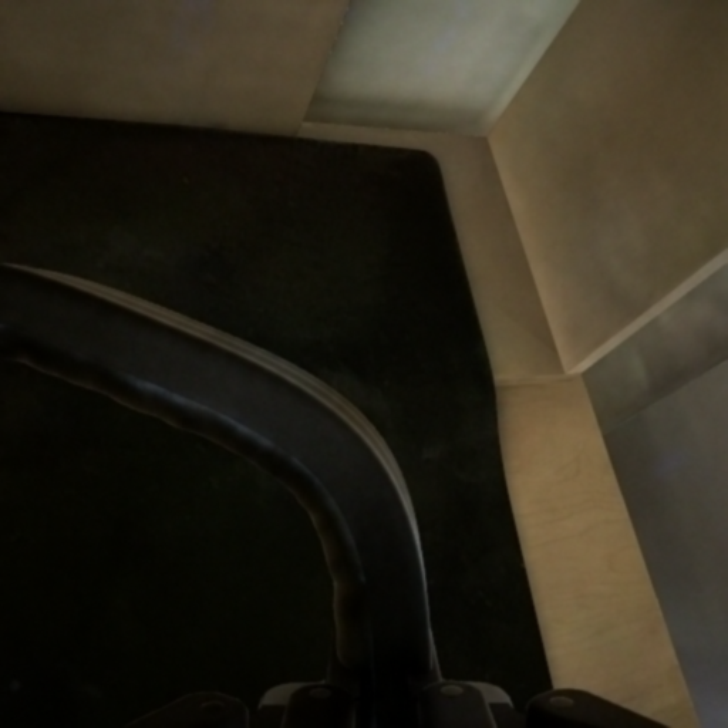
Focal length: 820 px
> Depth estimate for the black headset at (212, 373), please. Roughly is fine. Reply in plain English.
The distance between the camera and the black headset at (212, 373) comes out to 16 cm.
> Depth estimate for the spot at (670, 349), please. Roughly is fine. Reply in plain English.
The distance between the camera and the spot at (670, 349) comes out to 113 cm.
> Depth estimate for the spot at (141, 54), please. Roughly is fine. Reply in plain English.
The distance between the camera and the spot at (141, 54) comes out to 58 cm.
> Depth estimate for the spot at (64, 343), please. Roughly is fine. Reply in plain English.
The distance between the camera and the spot at (64, 343) comes out to 16 cm.
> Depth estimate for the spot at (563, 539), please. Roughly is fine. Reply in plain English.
The distance between the camera and the spot at (563, 539) comes out to 63 cm.
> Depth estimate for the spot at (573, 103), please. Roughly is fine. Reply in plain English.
The distance between the camera and the spot at (573, 103) comes out to 65 cm.
